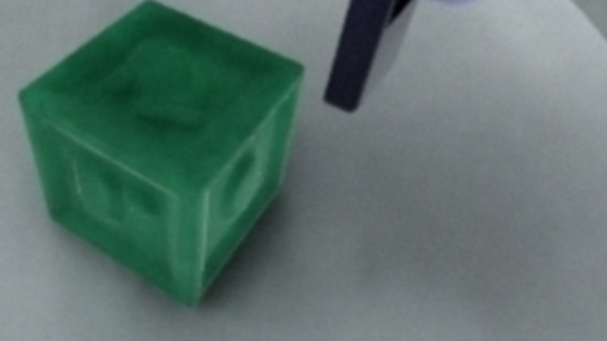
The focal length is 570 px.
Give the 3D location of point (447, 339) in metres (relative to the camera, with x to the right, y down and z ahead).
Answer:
(0.038, 0.046, 0.172)

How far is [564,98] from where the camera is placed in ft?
0.827

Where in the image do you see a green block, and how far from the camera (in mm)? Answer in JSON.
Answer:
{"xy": [200, 155], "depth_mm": 129}

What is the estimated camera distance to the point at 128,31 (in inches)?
6.06

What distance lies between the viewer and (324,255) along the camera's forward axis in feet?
0.597

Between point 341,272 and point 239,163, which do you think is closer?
point 239,163

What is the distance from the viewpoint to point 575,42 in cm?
28.1

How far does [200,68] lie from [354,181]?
7.6 cm

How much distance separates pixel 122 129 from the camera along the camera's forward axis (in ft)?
0.427

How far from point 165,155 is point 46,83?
3.8 centimetres

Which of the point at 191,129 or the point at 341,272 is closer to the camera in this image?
the point at 191,129

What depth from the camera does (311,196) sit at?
0.643 feet

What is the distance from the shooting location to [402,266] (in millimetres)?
185

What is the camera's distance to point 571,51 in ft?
0.906

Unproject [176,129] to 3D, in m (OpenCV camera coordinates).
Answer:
(-0.031, -0.010, 0.135)

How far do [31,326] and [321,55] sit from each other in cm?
15.6

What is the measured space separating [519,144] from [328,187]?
3.11 inches
